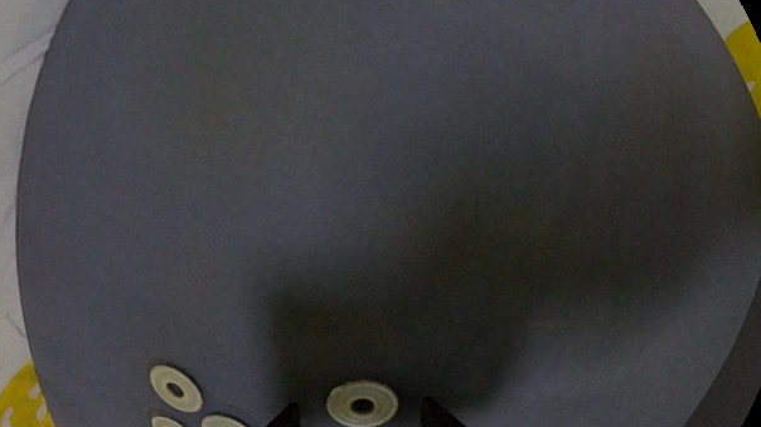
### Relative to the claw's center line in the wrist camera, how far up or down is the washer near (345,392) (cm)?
up: 0.7

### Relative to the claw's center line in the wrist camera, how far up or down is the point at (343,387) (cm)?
up: 1.0

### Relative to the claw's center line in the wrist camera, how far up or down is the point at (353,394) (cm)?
up: 0.6

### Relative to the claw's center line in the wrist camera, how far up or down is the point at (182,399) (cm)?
down: 1.3

